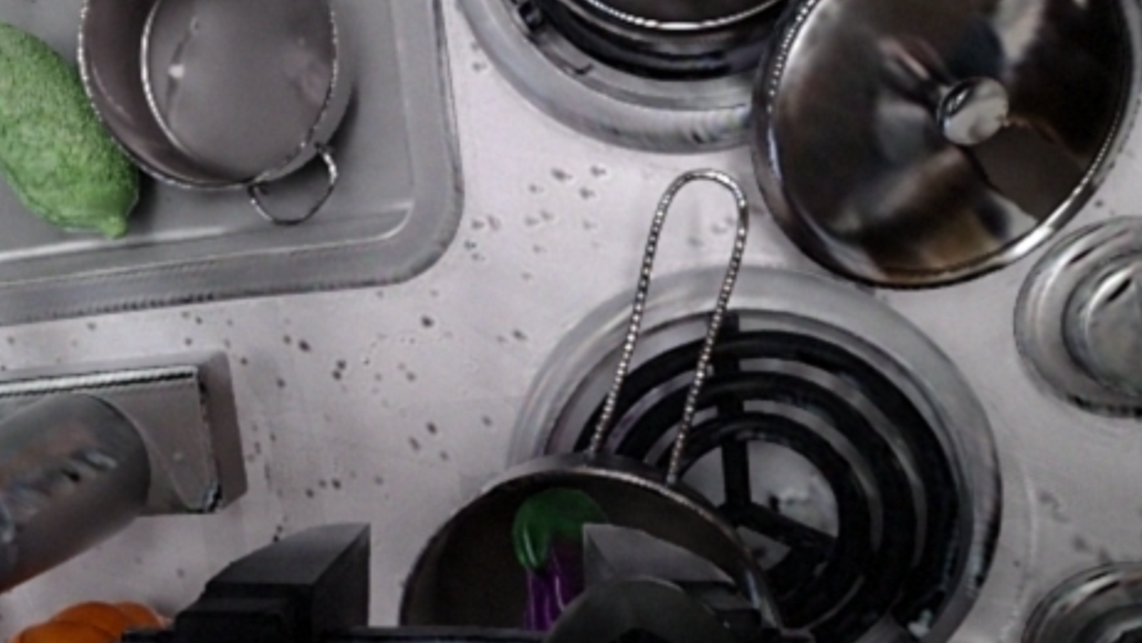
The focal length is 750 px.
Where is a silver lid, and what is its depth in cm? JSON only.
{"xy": [940, 124], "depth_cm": 16.9}
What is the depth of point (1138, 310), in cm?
18.1
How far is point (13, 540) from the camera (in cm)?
17.6
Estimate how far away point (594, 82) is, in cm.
19.8
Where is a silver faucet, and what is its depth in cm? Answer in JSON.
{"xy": [95, 461], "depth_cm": 20.1}
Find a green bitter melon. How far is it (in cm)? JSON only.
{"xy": [6, 65], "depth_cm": 25.9}
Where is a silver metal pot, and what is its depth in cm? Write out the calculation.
Pixel: (231, 48)
Opposite edges: (79, 35), (352, 80)
Size in the image = √((352 − 79)² + (80 − 35)²) = 277 px
Actual size ≈ 9.7 cm
Distance = focal length × actual size / size in the image = 750 × 9.7 / 277 = 26.3 cm
